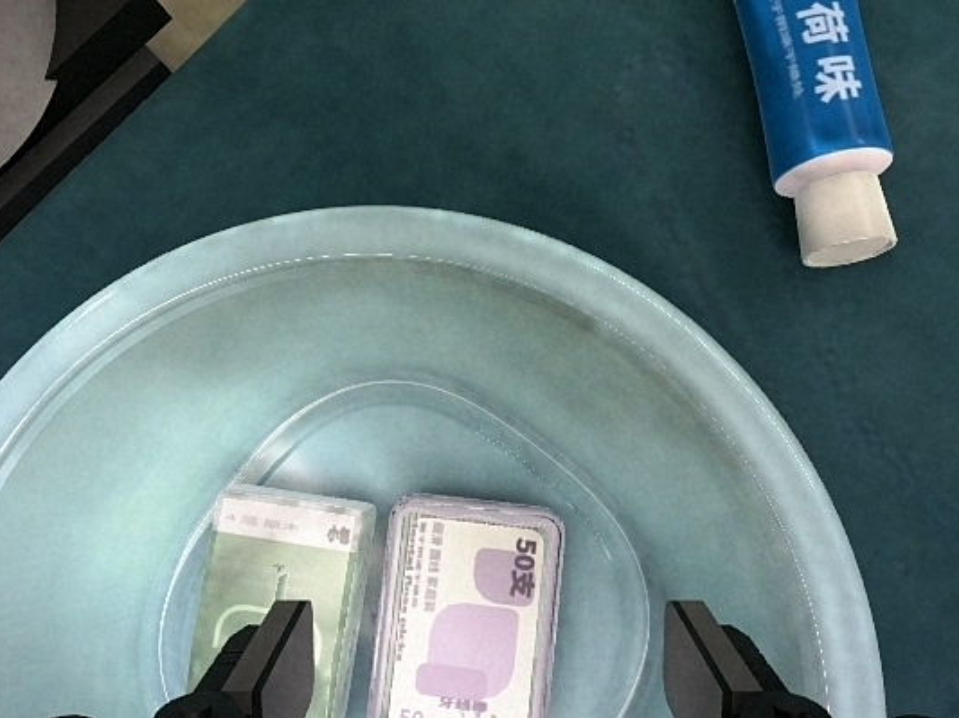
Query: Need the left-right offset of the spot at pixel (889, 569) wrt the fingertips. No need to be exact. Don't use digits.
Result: Right by fourteen centimetres.
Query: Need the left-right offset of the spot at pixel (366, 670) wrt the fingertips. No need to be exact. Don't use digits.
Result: Left by four centimetres.
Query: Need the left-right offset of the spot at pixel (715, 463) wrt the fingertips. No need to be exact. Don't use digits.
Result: Right by six centimetres.
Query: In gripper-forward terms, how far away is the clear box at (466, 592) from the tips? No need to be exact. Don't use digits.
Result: Eight centimetres.
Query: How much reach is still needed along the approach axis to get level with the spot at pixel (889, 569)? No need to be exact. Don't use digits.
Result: Ten centimetres.
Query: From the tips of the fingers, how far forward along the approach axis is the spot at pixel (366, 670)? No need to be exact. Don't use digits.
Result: Ten centimetres.
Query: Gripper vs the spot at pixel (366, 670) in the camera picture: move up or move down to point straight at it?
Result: Down.
